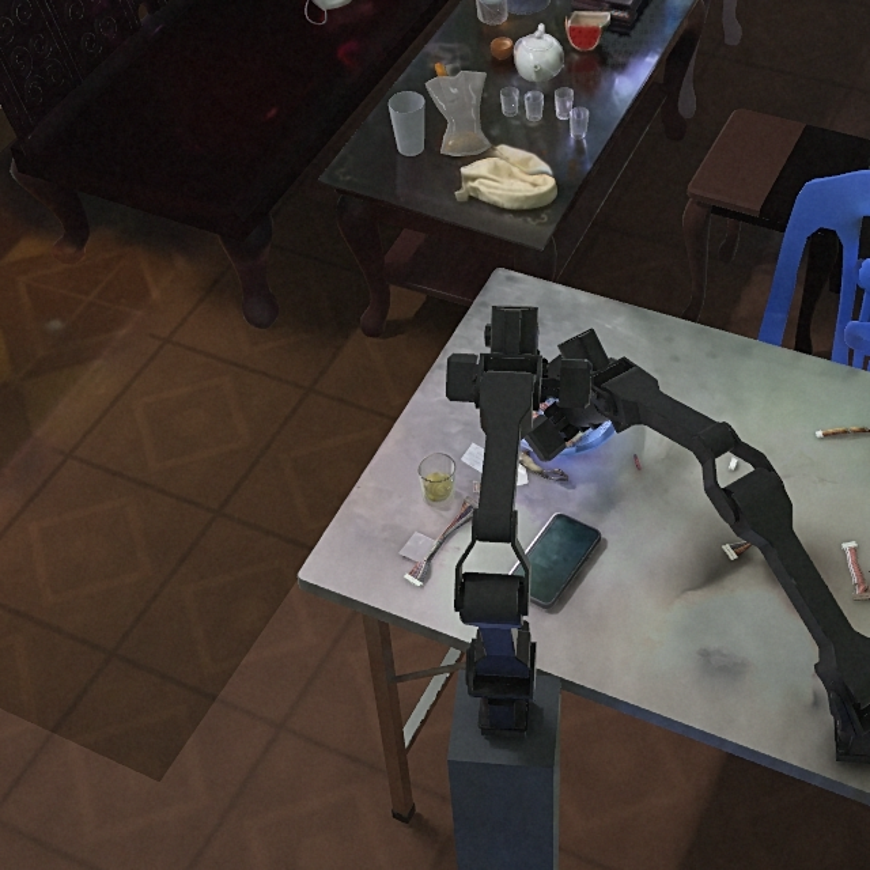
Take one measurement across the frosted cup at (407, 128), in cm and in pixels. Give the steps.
Real span ≈ 13.8 cm
Edges: (407, 91), (407, 156)
Span in the image = 156 - 91 = 65 px
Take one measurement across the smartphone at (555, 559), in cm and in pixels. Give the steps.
Real span ≈ 8.3 cm
Edges: (532, 542), (576, 574)
Span in the image = √((576 - 532)² + (574 - 542)²) = 54 px
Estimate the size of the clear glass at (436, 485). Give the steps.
Real span ≈ 8.1 cm
Edges: (436, 453), (436, 507)
Span in the image = 507 - 453 = 54 px
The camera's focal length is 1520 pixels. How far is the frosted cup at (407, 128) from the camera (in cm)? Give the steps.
Distance from the camera = focal length · real span / span in the image = 1520 · 13.8 / 65 = 322.7 cm
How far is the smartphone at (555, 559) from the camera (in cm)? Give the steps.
Distance from the camera = focal length · real span / span in the image = 1520 · 8.3 / 54 = 233.6 cm
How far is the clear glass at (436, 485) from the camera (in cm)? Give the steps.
Distance from the camera = focal length · real span / span in the image = 1520 · 8.1 / 54 = 228.0 cm
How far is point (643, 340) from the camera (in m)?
2.481
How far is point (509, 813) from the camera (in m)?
2.085
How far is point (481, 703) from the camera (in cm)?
201.9
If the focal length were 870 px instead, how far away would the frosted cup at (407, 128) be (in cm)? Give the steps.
Distance from the camera = focal length · real span / span in the image = 870 · 13.8 / 65 = 184.7 cm
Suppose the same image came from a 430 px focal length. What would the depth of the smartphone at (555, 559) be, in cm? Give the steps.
Distance from the camera = focal length · real span / span in the image = 430 · 8.3 / 54 = 66.1 cm
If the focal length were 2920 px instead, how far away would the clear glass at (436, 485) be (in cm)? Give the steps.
Distance from the camera = focal length · real span / span in the image = 2920 · 8.1 / 54 = 438.0 cm
